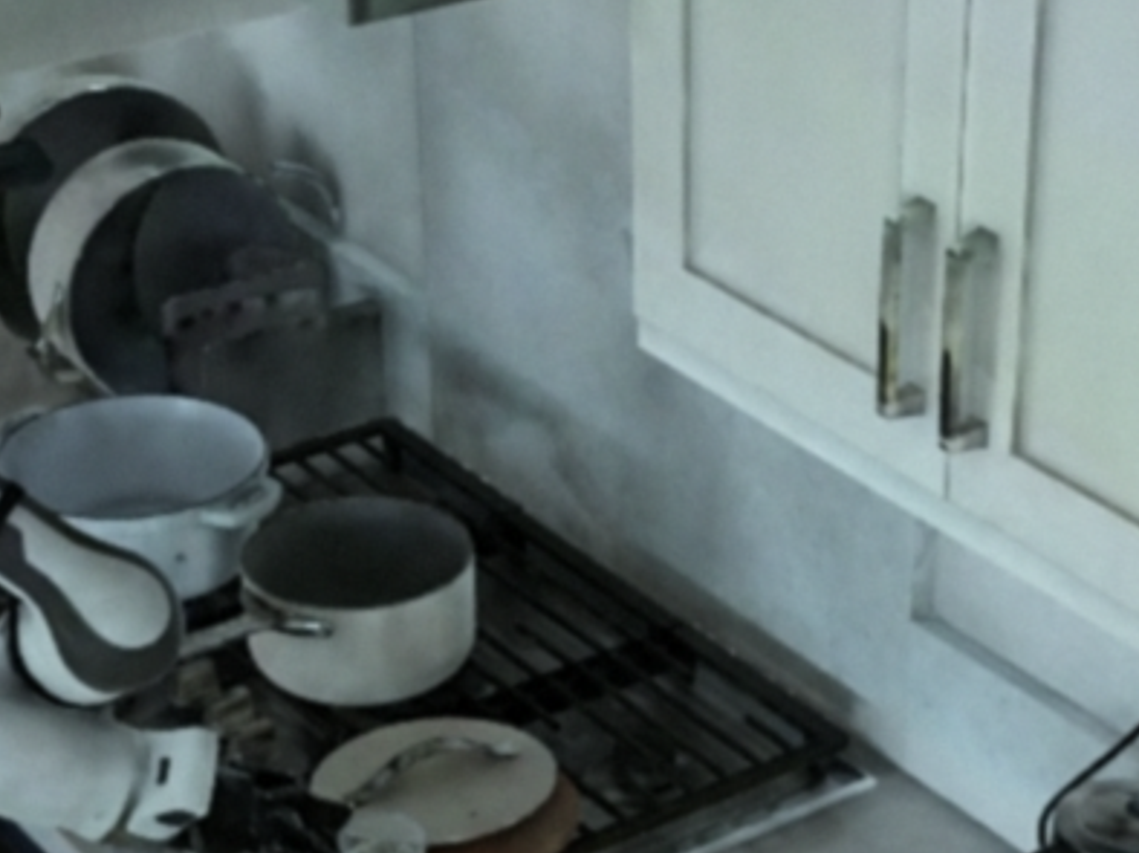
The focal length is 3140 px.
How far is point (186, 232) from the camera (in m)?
3.300
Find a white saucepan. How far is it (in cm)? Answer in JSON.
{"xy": [403, 565], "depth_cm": 283.0}
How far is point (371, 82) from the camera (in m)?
3.156
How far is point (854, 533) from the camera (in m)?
2.691
